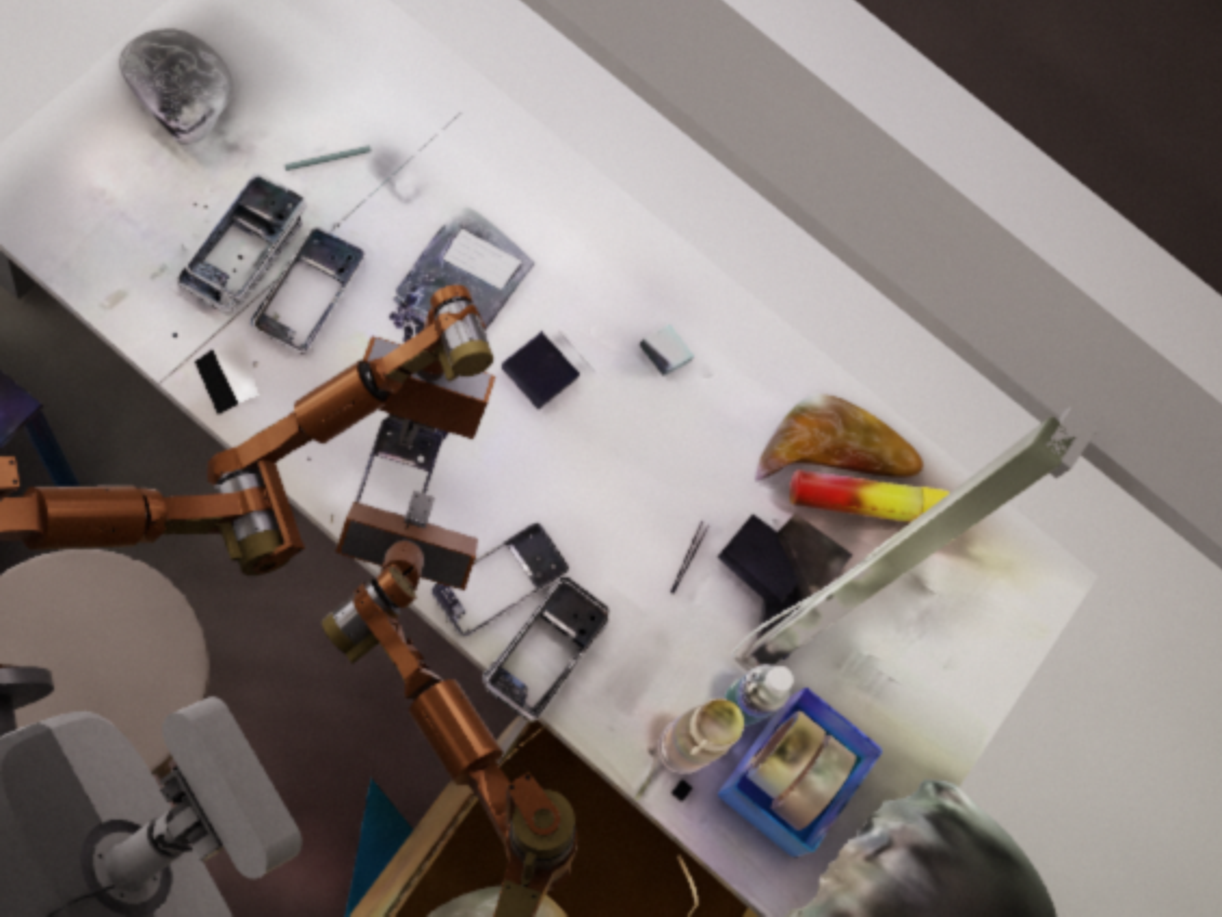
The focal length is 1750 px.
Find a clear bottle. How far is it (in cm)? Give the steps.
Location: (706, 738)
Edge pixels: (685, 714), (717, 757)
Size in the image = sqrt((717 - 685)^2 + (757 - 714)^2) = 54 px
Physical size: about 6.6 cm
Distance from the camera = focal length * physical size / size in the image = 1750 * 6.6 / 54 = 213.9 cm
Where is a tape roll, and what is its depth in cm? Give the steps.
Location: (790, 758)
Edge pixels: (760, 787), (812, 721)
Size in the image = sqrt((812 - 760)^2 + (787 - 721)^2) = 84 px
Physical size: about 10.5 cm
Distance from the camera = focal length * physical size / size in the image = 1750 * 10.5 / 84 = 218.8 cm
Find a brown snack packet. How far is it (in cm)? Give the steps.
Location: (827, 429)
Edge pixels: (837, 398), (839, 469)
Size in the image = sqrt((839 - 837)^2 + (469 - 398)^2) = 71 px
Physical size: about 10.3 cm
Distance from the camera = focal length * physical size / size in the image = 1750 * 10.3 / 71 = 253.9 cm
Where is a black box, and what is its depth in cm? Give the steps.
Location: (543, 383)
Edge pixels: (521, 347), (558, 393)
Size in the image = sqrt((558 - 521)^2 + (393 - 347)^2) = 59 px
Physical size: about 8.1 cm
Distance from the camera = focal length * physical size / size in the image = 1750 * 8.1 / 59 = 240.3 cm
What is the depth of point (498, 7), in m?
2.567
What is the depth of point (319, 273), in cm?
235.5
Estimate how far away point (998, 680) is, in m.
2.399
